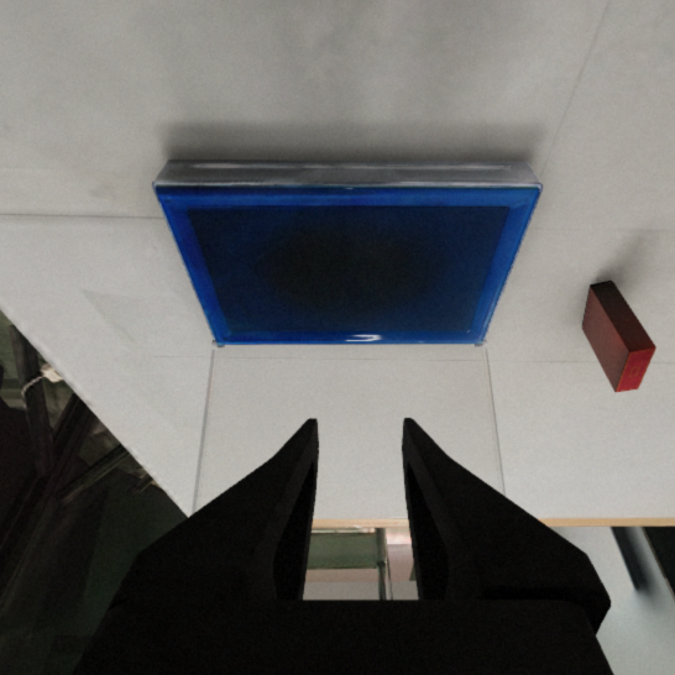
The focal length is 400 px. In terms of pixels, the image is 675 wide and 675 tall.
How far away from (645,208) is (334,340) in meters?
0.145

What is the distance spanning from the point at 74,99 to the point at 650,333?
283 millimetres

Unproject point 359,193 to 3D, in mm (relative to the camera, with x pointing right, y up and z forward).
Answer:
(8, 49, 137)

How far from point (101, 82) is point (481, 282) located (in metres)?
0.152

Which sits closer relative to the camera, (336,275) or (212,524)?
(212,524)

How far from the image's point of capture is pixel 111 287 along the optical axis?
19.8 cm

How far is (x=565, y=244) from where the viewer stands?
0.171 metres

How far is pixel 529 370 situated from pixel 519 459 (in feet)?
0.440

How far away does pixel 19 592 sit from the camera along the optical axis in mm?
1398

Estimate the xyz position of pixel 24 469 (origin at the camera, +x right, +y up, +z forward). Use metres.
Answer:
(-1.050, -0.447, 1.394)

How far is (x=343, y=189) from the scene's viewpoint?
0.136m

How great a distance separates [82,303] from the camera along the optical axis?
0.207m

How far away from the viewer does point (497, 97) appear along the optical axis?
13.0 cm

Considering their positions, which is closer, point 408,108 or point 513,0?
point 513,0

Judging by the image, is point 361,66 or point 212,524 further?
point 361,66

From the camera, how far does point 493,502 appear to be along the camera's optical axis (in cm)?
7.7

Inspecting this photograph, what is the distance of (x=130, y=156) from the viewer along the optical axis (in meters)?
0.150
